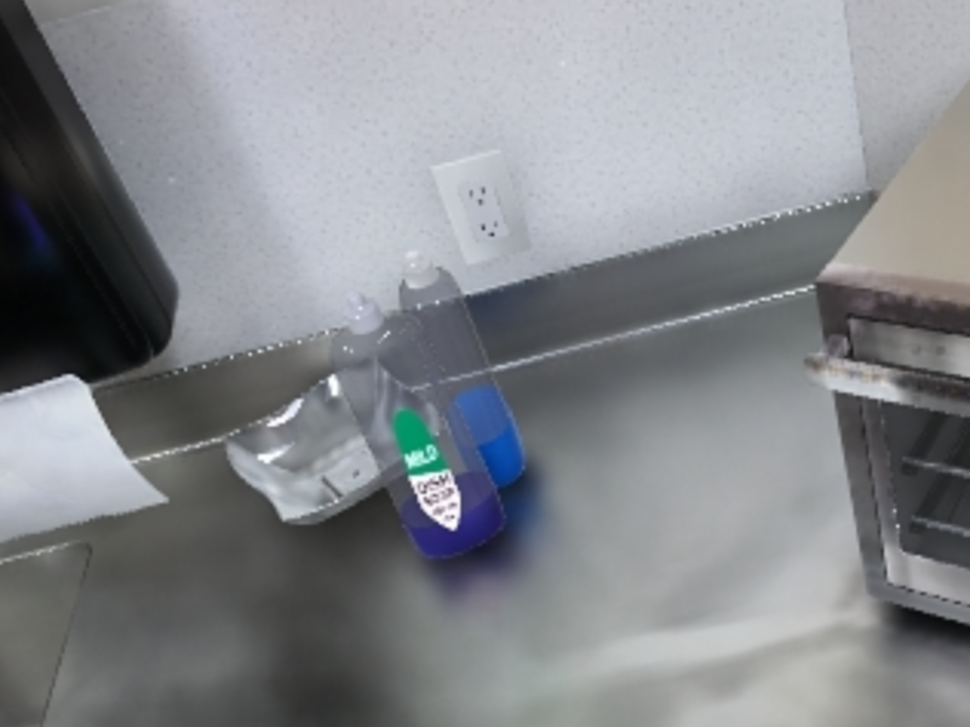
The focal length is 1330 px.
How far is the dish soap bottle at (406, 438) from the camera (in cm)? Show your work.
True size ~ 8.4 cm
Edge pixels: (371, 454), (462, 414)
Size in the image = sqrt((462 - 371)**2 + (454 - 414)**2) = 99 px
Distance from the camera = focal length * true size / size in the image = 1330 * 8.4 / 99 = 112.8 cm
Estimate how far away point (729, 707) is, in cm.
102.5
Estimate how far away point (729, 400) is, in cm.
130.2
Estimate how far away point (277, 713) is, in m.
1.12
